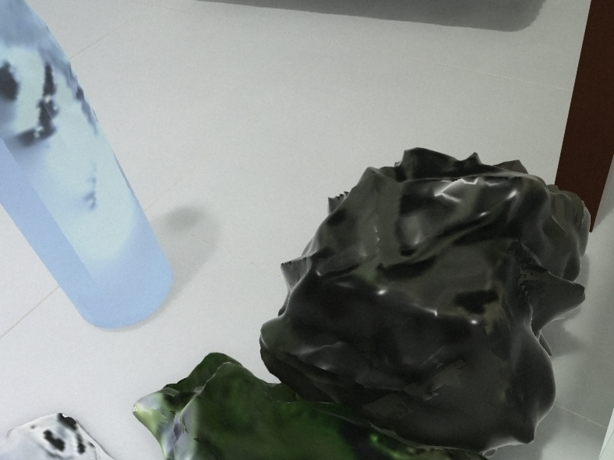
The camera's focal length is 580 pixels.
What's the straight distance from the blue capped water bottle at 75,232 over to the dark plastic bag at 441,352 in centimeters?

24

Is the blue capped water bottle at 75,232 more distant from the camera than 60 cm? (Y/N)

N

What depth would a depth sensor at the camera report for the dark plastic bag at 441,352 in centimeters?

28

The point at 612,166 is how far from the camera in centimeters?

42

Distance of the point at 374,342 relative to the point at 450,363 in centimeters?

4

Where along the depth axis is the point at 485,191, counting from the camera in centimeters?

33

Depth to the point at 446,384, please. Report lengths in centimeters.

29

